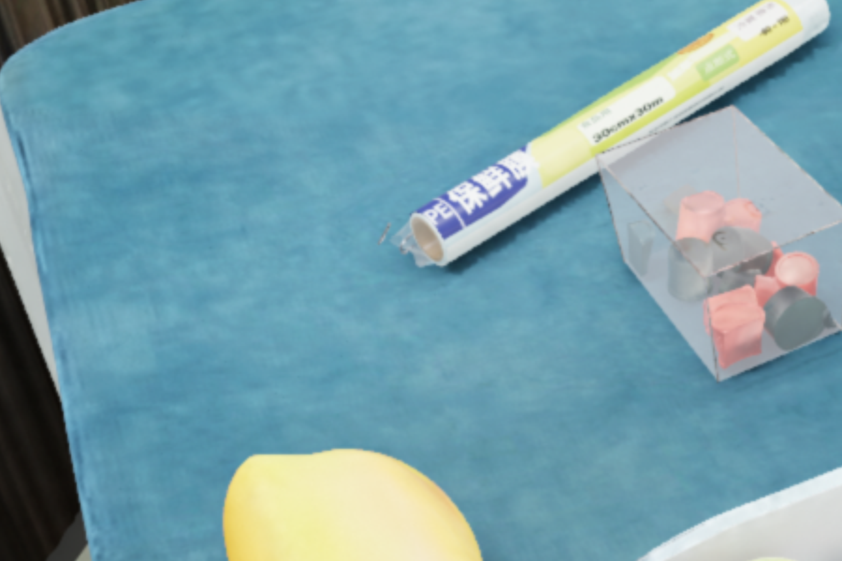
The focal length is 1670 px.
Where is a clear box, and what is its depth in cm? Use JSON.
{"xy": [710, 191], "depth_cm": 83.7}
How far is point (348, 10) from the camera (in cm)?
115.0
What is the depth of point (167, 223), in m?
1.014
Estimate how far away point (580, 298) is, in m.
0.906
